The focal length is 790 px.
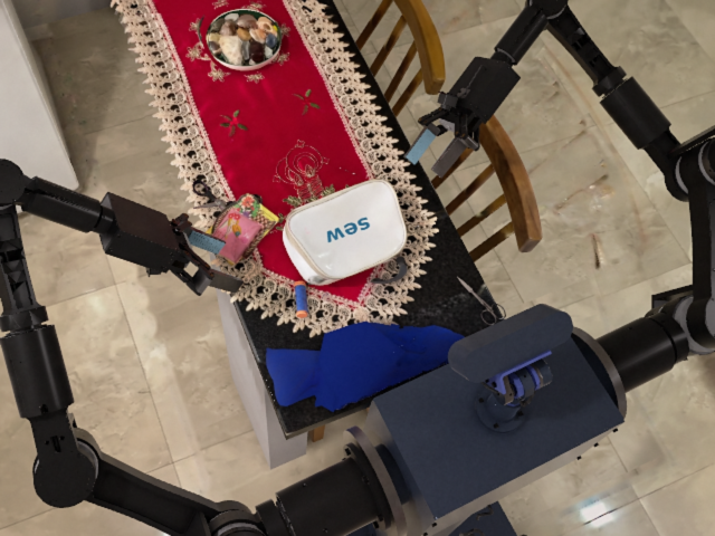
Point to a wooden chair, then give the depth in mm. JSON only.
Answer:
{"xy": [416, 10], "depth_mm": 1813}

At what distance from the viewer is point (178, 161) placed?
1.409m

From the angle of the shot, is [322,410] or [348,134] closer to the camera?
[322,410]

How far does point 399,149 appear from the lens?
4.774ft

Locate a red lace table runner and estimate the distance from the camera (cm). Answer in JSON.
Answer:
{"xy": [304, 107], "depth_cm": 148.0}

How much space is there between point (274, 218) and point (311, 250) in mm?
126

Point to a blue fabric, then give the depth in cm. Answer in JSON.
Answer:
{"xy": [377, 367], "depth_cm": 124.3}

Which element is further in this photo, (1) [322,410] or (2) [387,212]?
(2) [387,212]

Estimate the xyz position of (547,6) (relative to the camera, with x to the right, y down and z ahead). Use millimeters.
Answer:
(308, -423, 1282)

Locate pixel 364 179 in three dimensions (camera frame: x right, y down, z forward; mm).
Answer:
(13, -159, 1417)

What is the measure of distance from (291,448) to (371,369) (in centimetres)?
97.7

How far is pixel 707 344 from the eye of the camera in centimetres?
120.7

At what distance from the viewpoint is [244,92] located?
1486 millimetres

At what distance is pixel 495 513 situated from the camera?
6.487ft

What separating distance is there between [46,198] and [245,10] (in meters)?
0.725

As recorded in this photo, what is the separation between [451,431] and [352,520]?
0.592ft

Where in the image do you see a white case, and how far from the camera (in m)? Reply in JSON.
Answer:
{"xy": [329, 233], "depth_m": 1.287}

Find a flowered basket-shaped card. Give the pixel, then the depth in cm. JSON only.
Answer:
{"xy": [253, 208], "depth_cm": 136.1}

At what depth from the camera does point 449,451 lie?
3.471 feet

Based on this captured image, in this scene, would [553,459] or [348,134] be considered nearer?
[553,459]

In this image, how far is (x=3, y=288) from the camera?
3.218 ft

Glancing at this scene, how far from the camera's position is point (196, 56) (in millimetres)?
1516

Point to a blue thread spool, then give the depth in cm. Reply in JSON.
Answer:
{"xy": [301, 297], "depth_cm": 128.1}
